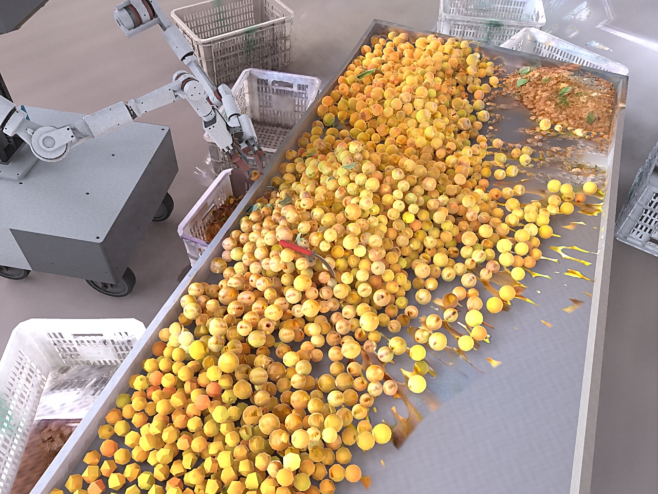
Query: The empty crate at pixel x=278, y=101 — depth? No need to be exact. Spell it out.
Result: two hundred fifty-seven centimetres
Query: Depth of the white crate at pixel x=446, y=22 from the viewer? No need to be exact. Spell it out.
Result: two hundred ninety-one centimetres
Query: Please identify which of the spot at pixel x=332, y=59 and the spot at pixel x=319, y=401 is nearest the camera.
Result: the spot at pixel x=319, y=401
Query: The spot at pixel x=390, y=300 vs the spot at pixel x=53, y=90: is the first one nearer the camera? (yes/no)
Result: yes
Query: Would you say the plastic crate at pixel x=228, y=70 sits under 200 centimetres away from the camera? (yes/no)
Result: no
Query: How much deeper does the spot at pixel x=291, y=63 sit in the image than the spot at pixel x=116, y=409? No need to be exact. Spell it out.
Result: one hundred seventy-four centimetres
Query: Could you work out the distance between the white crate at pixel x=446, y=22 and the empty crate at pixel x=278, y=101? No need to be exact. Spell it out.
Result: one hundred two centimetres
